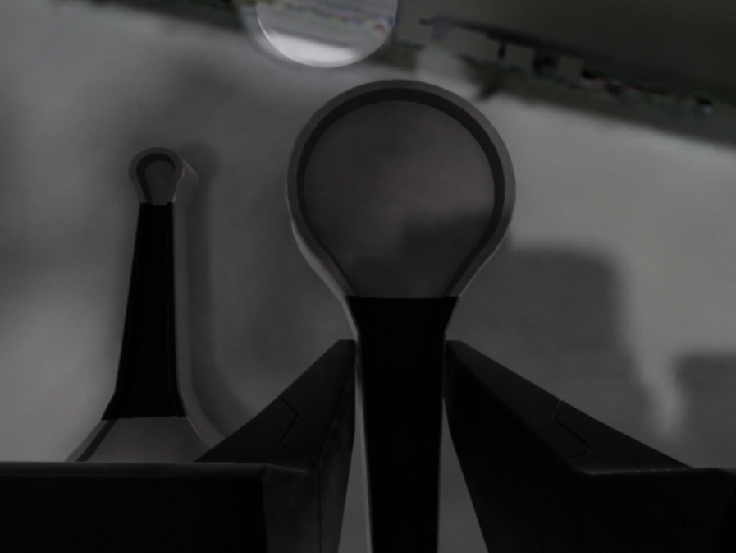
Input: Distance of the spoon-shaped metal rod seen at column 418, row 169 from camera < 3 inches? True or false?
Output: False
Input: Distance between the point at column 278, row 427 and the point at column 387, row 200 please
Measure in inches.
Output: 2.4 inches
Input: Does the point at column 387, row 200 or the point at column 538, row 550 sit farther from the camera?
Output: The point at column 387, row 200
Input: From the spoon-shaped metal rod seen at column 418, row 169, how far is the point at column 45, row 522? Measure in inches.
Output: 3.8 inches
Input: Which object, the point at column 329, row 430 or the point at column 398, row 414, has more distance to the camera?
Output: The point at column 398, row 414
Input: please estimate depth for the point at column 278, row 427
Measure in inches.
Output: 2.5 inches
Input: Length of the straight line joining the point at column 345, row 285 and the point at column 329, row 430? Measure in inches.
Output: 1.6 inches
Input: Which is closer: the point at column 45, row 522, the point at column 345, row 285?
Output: The point at column 45, row 522
